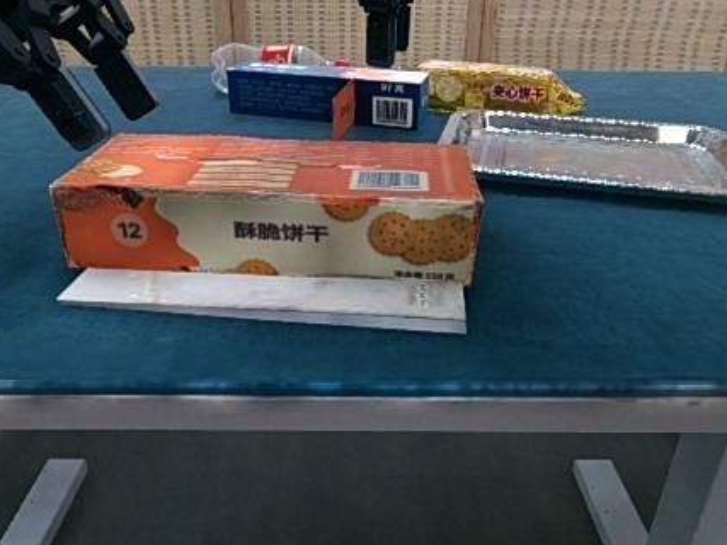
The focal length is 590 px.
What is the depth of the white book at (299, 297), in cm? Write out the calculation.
Physical size: about 20.5 cm
Edges: (75, 282), (464, 308)
Size in the image = sqrt((464 - 75)^2 + (308 - 282)^2) = 390 px
Distance from the camera = focal length * physical size / size in the image = 590 * 20.5 / 390 = 31.0 cm
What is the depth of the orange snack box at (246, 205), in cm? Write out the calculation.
Physical size: about 22.4 cm
Edges: (51, 196), (481, 216)
Size in the image = sqrt((481 - 51)^2 + (216 - 196)^2) = 430 px
Distance from the camera = focal length * physical size / size in the image = 590 * 22.4 / 430 = 30.7 cm
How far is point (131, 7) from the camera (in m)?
1.15
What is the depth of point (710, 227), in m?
0.40
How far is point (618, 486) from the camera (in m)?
1.08
